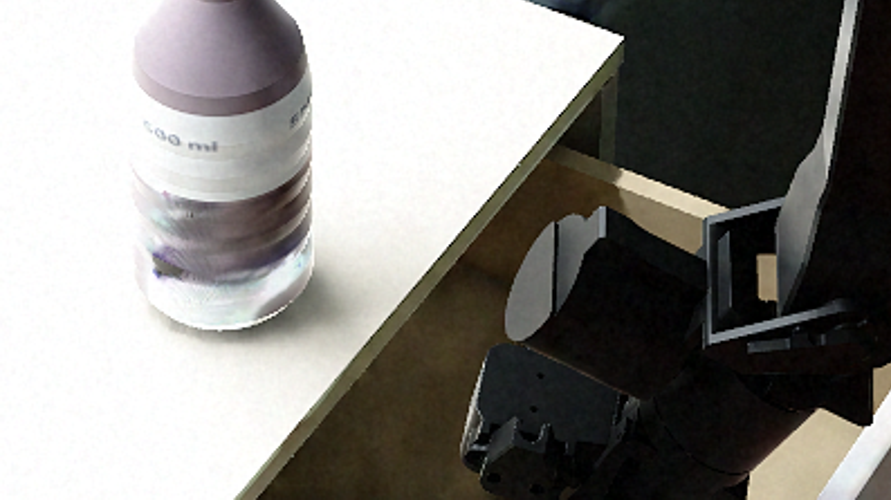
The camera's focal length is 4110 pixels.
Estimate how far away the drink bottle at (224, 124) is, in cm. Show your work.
Actual size ≈ 7.6 cm
Edge pixels: (128, 124), (311, 124)
Size in pixels = 311 − 128 = 183 px
Depth = focal length × actual size / size in pixels = 4110 × 7.6 / 183 = 170.7 cm
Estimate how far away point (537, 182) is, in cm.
195.6
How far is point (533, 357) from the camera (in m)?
1.720
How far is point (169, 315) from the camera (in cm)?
176.9
